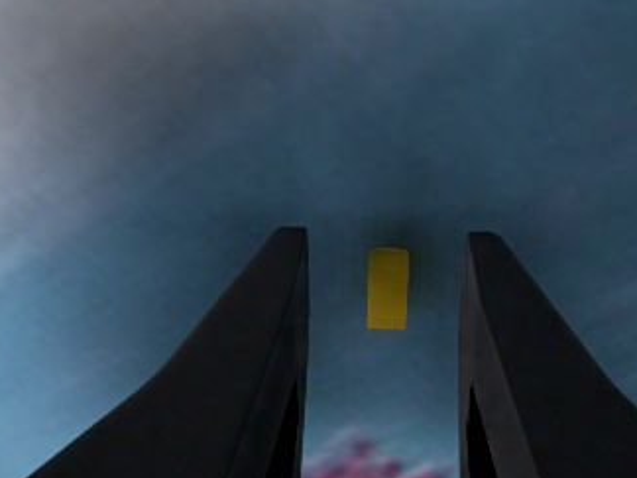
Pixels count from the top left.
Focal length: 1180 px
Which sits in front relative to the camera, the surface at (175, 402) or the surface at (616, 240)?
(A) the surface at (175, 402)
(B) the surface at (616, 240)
A
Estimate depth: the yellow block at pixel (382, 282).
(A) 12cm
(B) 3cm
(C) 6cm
A
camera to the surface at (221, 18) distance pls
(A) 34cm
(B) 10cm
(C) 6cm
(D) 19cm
B
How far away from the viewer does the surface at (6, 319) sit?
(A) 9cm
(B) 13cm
B
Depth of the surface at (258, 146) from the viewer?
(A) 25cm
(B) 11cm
B
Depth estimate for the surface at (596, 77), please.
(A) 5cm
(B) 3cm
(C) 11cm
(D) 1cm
C
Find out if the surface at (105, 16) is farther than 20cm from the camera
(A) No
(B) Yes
A
